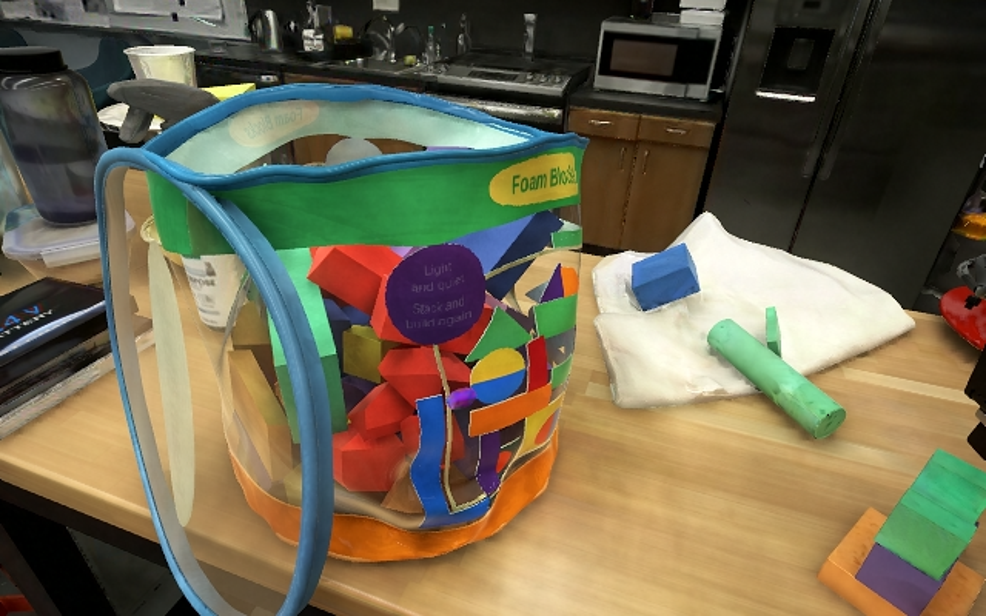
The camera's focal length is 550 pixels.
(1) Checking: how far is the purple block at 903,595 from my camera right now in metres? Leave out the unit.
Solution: 0.347
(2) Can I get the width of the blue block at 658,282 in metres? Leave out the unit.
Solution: 0.084
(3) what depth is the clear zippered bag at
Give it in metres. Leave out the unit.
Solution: 0.275
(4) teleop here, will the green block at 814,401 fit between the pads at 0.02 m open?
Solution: no
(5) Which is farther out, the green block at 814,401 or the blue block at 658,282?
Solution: blue block
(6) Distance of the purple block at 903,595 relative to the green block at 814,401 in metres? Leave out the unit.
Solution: 0.190
